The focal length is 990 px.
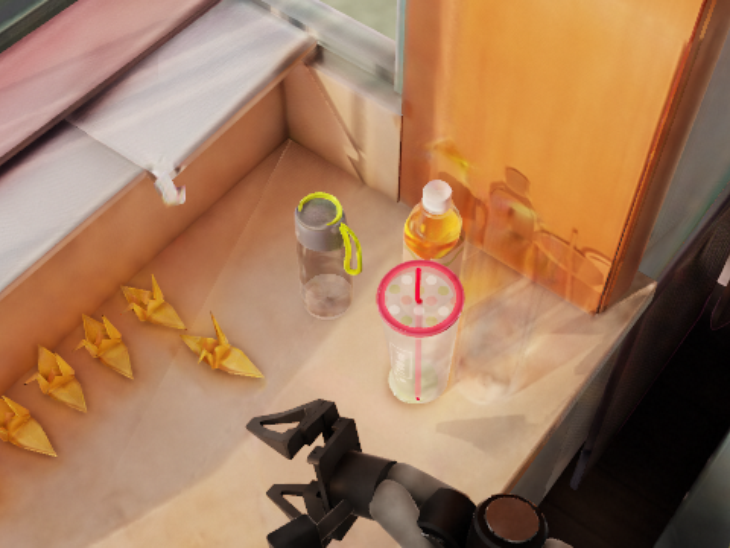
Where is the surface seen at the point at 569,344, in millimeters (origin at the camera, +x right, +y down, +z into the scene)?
(249, 86, 1200)

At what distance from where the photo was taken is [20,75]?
3.941ft

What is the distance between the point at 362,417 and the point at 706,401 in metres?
1.111

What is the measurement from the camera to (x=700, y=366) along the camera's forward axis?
2.053m

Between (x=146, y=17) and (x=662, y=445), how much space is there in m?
1.292

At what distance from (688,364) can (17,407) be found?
142.2 centimetres

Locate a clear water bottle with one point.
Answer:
[314, 271]

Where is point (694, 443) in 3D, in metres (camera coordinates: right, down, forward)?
(0.652, 0.336, 1.952)

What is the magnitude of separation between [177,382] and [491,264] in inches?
16.69

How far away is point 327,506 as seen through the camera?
900mm

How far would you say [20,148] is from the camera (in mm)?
1148

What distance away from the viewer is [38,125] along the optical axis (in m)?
1.158

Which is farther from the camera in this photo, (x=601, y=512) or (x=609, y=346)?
(x=601, y=512)

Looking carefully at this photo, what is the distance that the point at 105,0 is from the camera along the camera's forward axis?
1.277 meters

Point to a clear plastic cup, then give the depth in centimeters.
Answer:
[426, 314], 101.2 centimeters

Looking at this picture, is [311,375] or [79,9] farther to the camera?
[79,9]

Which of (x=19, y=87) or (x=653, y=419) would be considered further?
(x=653, y=419)

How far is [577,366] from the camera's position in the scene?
1.183 meters

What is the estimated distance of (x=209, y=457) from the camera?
111.7 cm

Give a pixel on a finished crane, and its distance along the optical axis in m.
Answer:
(212, 353), 1.179 m
